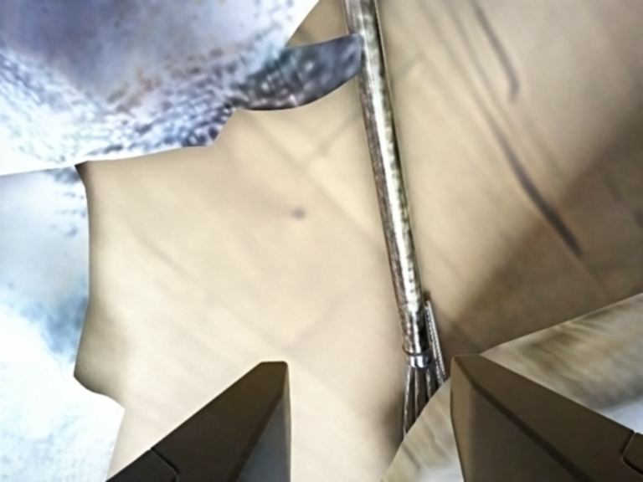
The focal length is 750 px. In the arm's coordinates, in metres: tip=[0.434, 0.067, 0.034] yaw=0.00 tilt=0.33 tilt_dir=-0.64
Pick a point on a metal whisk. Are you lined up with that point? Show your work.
Metal whisk: pixel (364, 16)
Going straight down, the gripper lands at: (281, 232)
Error right in the picture ≈ 0.017 m
Error up in the picture ≈ 0.045 m
Picture right, in the arm's axes = (cos(yaw), sin(yaw)) = (cos(0.00), sin(0.00)) = (1.000, 0.000)
Picture up, in the arm's axes = (-sin(yaw), cos(yaw)) = (0.000, 1.000)
Move = error right * picture right + error up * picture up = 0.017 * (1.000, 0.000) + 0.045 * (0.000, 1.000) = (0.017, 0.045) m
New position = tip + move = (0.434, 0.067) + (0.017, 0.045) = (0.451, 0.112) m
Length of the move = sqrt(0.017^2 + 0.045^2) = 0.048 m
Lined up (within 0.02 m)? 0.048 >= 0.02, so no
